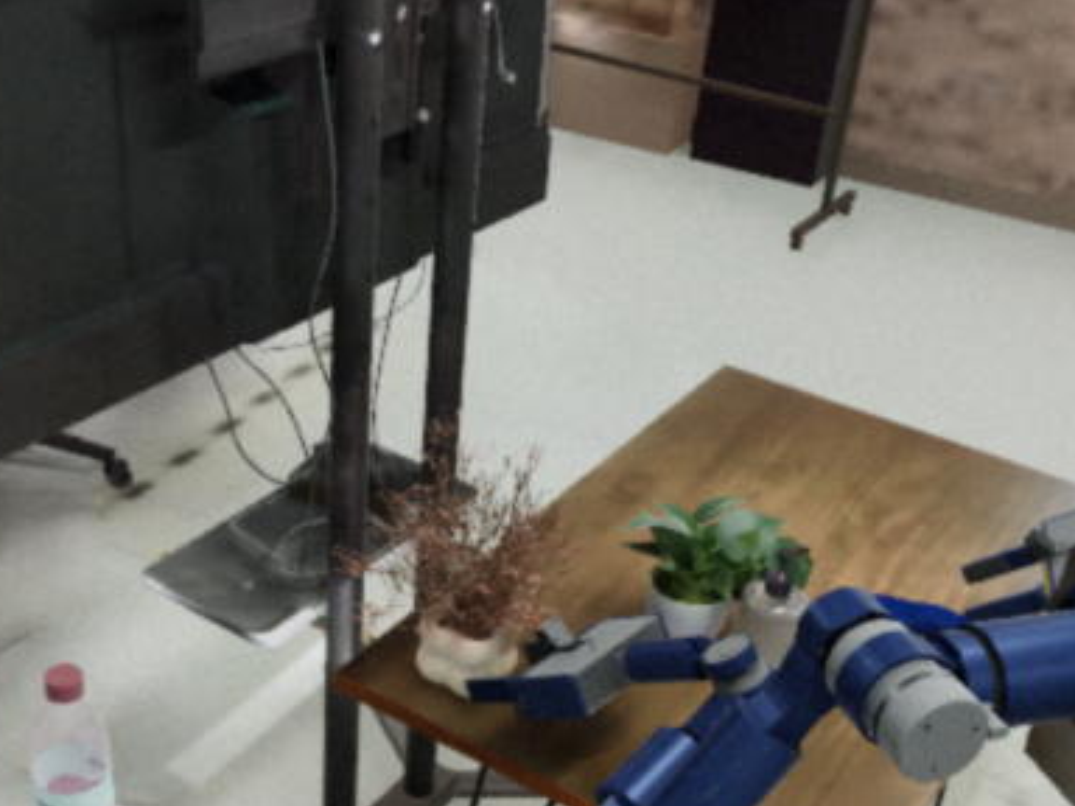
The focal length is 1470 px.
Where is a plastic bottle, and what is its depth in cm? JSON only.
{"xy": [88, 799], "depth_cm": 125.8}
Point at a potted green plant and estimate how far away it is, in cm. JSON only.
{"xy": [681, 600], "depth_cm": 166.2}
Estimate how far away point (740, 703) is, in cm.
117.5
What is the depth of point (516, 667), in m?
1.670
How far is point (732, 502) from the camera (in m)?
1.667
